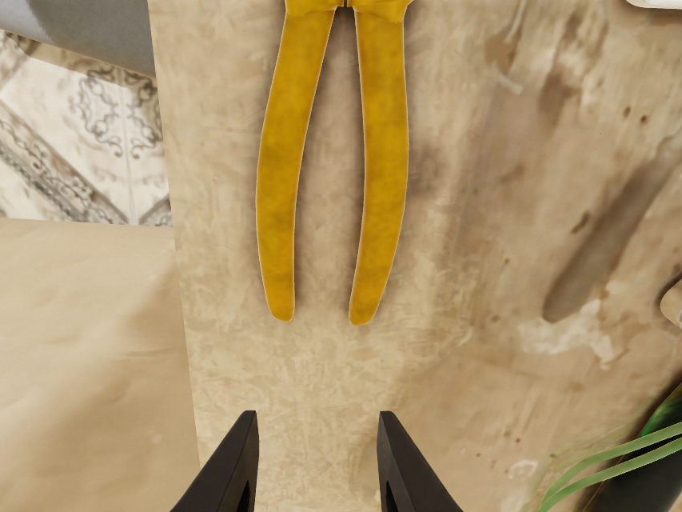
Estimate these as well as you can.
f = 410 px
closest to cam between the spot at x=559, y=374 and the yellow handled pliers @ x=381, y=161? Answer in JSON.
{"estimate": "yellow handled pliers @ x=381, y=161"}
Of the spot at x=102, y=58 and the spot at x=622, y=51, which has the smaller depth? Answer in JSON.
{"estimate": "spot at x=622, y=51"}
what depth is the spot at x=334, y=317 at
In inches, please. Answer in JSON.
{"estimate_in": 7.7}
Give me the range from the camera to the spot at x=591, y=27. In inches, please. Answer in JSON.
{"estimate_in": 5.7}
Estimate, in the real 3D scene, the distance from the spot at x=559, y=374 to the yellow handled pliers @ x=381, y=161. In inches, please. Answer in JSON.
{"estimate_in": 6.0}
